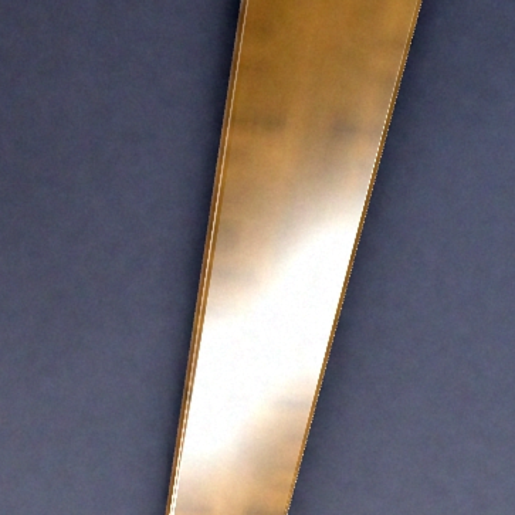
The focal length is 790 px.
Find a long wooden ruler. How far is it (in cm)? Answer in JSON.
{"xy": [304, 114], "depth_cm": 11.0}
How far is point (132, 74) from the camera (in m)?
0.112
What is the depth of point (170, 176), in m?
0.120
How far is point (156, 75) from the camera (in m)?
0.112
